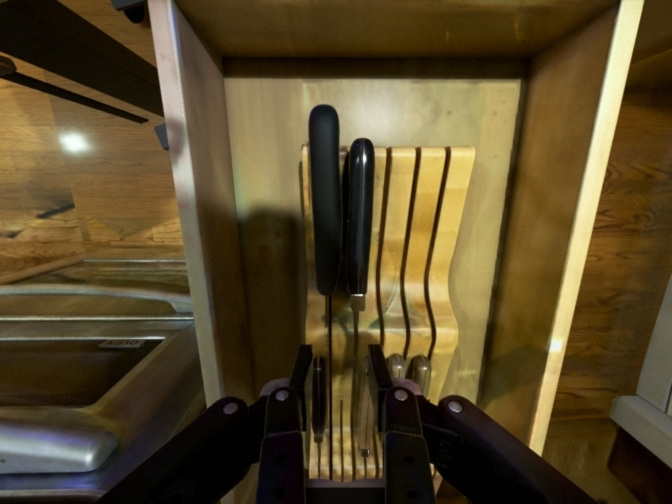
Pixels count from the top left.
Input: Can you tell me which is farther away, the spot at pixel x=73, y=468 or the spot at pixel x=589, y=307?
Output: spot at pixel x=589, y=307
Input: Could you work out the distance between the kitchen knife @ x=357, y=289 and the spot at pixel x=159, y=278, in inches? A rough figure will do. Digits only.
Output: 27
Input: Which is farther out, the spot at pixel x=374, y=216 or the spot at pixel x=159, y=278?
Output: spot at pixel x=159, y=278
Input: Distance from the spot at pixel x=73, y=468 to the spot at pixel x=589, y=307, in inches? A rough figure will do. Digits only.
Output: 65
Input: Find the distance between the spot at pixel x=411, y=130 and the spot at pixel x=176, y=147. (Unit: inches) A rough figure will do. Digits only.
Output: 8
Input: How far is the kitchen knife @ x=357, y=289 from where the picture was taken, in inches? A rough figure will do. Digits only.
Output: 8
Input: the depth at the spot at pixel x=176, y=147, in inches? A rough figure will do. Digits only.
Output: 7
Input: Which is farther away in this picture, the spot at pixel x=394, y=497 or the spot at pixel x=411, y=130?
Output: spot at pixel x=411, y=130
